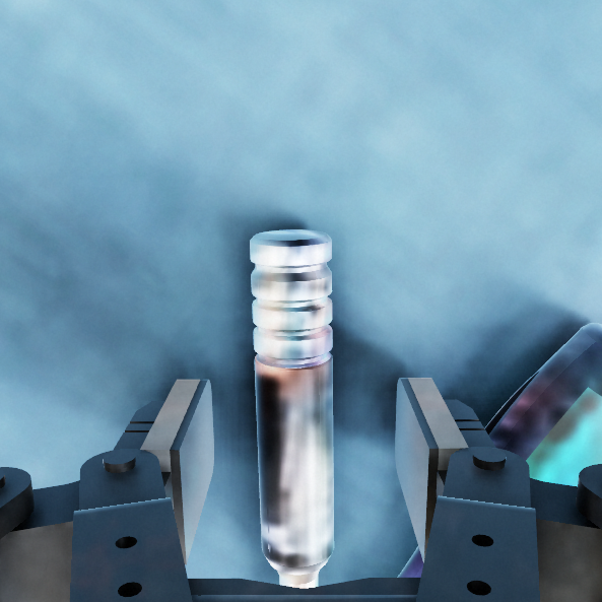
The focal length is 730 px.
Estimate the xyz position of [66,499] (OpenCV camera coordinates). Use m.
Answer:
(-0.036, 0.031, 0.111)

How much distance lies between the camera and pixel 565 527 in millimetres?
104

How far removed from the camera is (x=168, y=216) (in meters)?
0.15

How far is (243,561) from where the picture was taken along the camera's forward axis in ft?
0.57

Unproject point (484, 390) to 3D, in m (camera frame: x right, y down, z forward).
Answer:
(0.041, 0.020, 0.162)

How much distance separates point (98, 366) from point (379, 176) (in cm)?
7.4

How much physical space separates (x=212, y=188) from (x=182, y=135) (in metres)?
0.01

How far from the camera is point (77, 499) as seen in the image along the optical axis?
111 millimetres

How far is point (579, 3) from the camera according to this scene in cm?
14.3

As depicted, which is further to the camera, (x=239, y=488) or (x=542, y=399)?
(x=239, y=488)

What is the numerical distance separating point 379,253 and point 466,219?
0.064 ft

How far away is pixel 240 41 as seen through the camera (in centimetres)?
14.5

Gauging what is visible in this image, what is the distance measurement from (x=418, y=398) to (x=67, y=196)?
8.3cm

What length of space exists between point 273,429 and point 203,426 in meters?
0.01

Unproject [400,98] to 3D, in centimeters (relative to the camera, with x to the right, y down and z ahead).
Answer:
(2.0, -4.0, 14.7)

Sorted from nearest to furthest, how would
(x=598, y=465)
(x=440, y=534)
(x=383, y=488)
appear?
(x=440, y=534) < (x=598, y=465) < (x=383, y=488)

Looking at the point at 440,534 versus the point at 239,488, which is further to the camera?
the point at 239,488

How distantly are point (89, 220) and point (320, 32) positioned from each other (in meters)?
0.06

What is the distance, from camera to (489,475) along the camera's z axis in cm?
10.8

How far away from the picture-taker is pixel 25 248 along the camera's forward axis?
155 mm

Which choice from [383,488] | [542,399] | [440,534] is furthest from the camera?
[383,488]

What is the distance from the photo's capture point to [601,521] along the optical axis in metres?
0.10

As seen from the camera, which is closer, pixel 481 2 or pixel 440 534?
pixel 440 534
